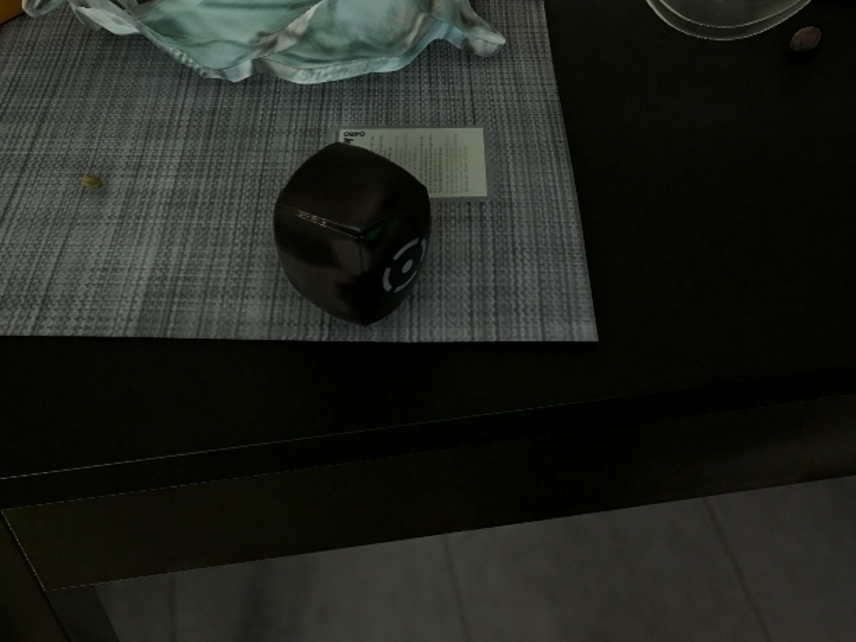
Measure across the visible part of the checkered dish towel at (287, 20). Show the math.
Actual size ≈ 19.3 cm
Edges: (79, 20), (484, 20)
Apparent size = 484 - 79 = 405 px
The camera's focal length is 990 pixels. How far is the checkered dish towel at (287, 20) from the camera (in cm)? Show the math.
Depth = focal length * actual size / apparent size = 990 * 19.3 / 405 = 47.2 cm
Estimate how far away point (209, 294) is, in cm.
36.1
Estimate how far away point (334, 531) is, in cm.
38.7
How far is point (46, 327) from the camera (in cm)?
35.3
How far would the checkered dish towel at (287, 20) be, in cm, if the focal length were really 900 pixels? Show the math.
Depth = focal length * actual size / apparent size = 900 * 19.3 / 405 = 42.9 cm
